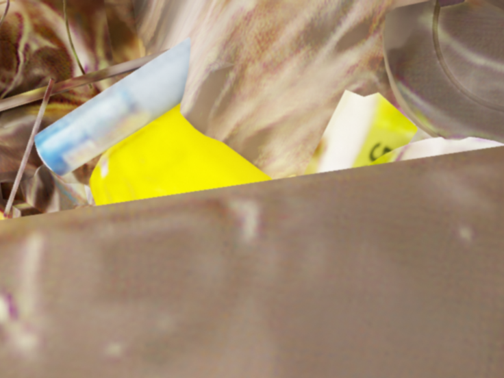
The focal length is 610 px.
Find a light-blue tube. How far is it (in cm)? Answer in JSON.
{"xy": [137, 91], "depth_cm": 46.8}
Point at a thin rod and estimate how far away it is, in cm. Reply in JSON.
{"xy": [31, 142], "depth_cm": 50.6}
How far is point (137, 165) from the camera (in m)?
0.500
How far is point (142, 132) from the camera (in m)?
0.494
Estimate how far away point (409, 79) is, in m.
0.364
